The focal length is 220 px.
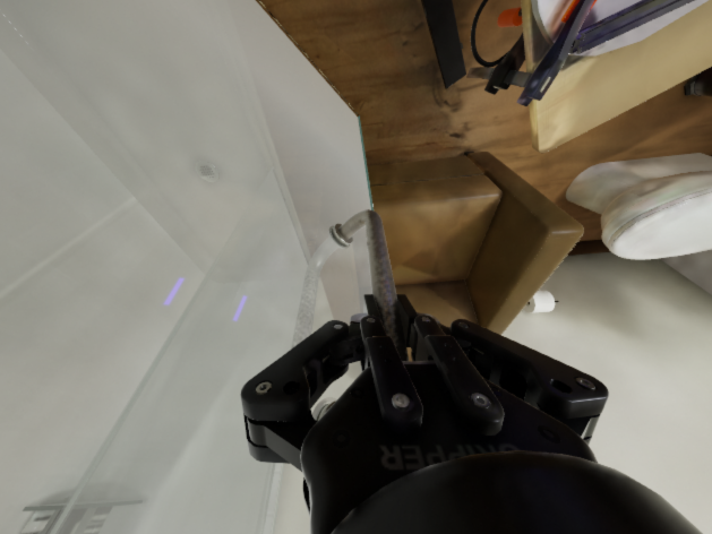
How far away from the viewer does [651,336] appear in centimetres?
109.1

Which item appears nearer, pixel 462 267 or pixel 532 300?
pixel 462 267

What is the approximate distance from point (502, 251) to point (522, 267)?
0.115 meters

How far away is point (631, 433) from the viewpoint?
0.855 m

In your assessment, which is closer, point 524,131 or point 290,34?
point 290,34

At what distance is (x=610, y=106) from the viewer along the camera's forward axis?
0.354 m

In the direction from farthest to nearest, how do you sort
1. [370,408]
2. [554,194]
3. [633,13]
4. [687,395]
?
[554,194] → [687,395] → [633,13] → [370,408]

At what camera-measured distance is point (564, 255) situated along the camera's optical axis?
2.168 ft

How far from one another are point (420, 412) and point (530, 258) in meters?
0.816

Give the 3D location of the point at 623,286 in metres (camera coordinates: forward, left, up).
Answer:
(1.295, -1.585, -0.119)

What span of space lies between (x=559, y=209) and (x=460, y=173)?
1.220ft

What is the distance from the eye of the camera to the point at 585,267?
1.417 meters

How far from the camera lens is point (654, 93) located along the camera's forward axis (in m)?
0.343

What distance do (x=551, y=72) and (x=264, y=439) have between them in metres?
0.473

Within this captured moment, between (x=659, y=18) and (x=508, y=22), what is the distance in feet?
0.645

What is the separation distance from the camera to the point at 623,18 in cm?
26.1

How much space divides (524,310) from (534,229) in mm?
809

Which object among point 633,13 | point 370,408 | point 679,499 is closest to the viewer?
point 370,408

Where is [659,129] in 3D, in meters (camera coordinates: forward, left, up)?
(1.063, -1.480, 0.669)

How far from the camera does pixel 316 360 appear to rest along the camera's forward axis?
95 millimetres

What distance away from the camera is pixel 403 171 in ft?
3.180

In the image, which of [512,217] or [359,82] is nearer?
[512,217]

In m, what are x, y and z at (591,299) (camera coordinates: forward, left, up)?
(1.261, -1.361, -0.187)
